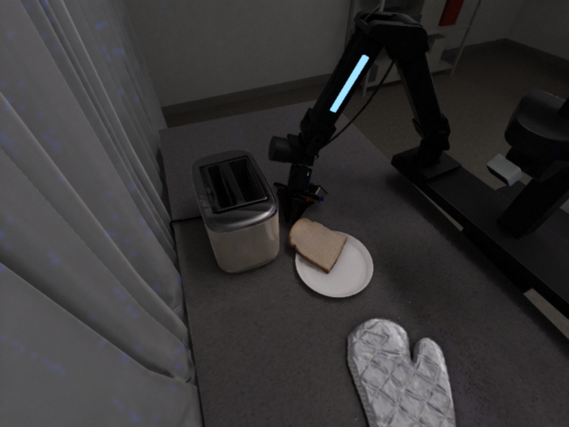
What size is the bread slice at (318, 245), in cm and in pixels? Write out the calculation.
Real size ≈ 13.8 cm
Edge pixels: (289, 231), (339, 256)
Size in pixels = sqrt((339 - 289)^2 + (256 - 231)^2) = 56 px
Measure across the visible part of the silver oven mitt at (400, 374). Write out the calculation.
Real size ≈ 18.1 cm
Edge pixels: (354, 382), (447, 367)
Size in pixels = sqrt((447 - 354)^2 + (382 - 367)^2) = 94 px
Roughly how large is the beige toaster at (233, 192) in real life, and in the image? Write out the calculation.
Real size ≈ 29.8 cm
Edge pixels: (220, 151), (258, 266)
Size in pixels = sqrt((258 - 220)^2 + (266 - 151)^2) = 121 px
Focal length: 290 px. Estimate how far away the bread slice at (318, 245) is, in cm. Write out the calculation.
Distance from the camera = focal length * real size / size in pixels = 290 * 13.8 / 56 = 71.5 cm
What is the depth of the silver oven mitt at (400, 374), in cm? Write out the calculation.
Distance from the camera = focal length * real size / size in pixels = 290 * 18.1 / 94 = 55.8 cm
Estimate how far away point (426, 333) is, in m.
0.605
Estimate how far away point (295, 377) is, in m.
0.552
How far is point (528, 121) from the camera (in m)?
0.394
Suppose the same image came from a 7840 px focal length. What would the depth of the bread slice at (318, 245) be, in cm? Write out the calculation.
Distance from the camera = focal length * real size / size in pixels = 7840 * 13.8 / 56 = 1932.0 cm
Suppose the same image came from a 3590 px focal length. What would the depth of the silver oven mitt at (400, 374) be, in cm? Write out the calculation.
Distance from the camera = focal length * real size / size in pixels = 3590 * 18.1 / 94 = 691.3 cm
